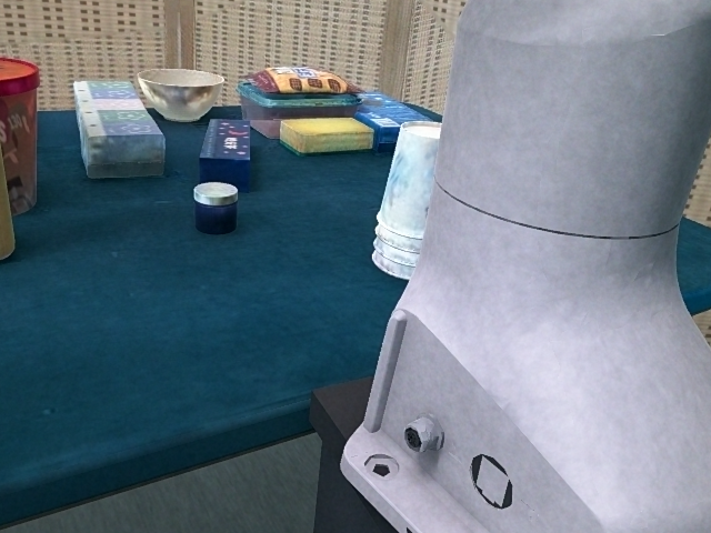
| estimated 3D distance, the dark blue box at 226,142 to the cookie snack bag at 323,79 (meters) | 0.24 |
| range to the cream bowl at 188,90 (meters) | 0.87 |
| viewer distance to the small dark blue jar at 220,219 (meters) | 0.58 |
